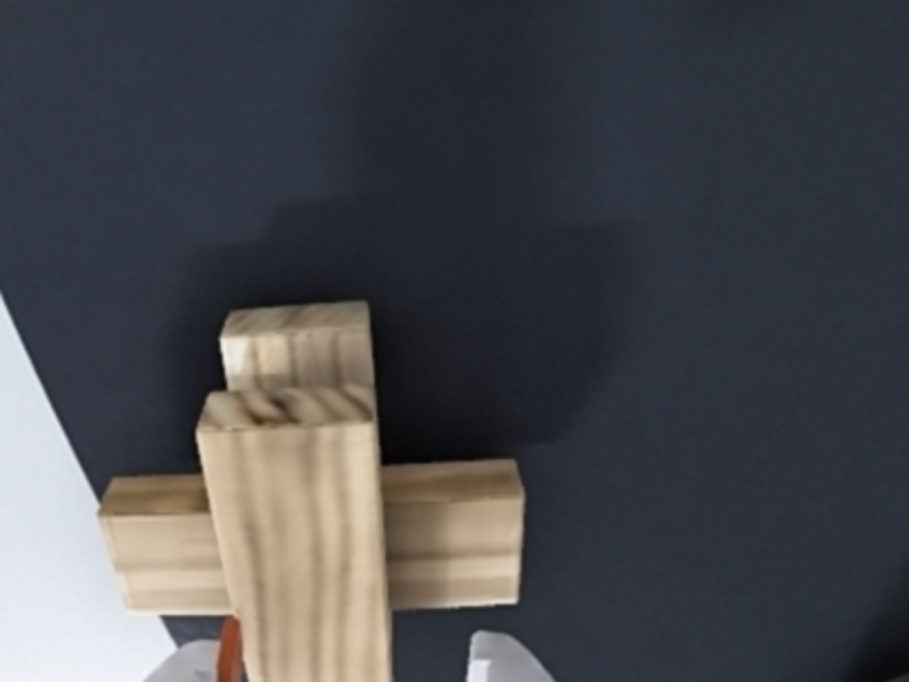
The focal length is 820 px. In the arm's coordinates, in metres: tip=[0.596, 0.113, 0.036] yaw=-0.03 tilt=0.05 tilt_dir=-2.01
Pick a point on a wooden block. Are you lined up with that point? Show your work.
Wooden block: at (330, 609)
Going straight down, the gripper lands at: (355, 588)
Offset right in the picture ≈ -0.003 m
Offset up in the picture ≈ -0.004 m
Picture right, in the arm's axes = (cos(yaw), sin(yaw)) = (cos(-0.03), sin(-0.03)) = (1.000, -0.030)
Picture up, in the arm's axes = (-sin(yaw), cos(yaw)) = (0.030, 1.000)
Move = offset right * picture right + offset up * picture up = -0.003 * (1.000, -0.030) + (-0.004) * (0.030, 1.000) = (-0.003, -0.004) m
Goal = tip + move = (0.596, 0.113) + (-0.003, -0.004) = (0.593, 0.109) m
Distance to move = sqrt((-0.003)^2 + (-0.004)^2) = 0.005 m
Lined up (within 0.02 m)? 0.005 < 0.02, so yes
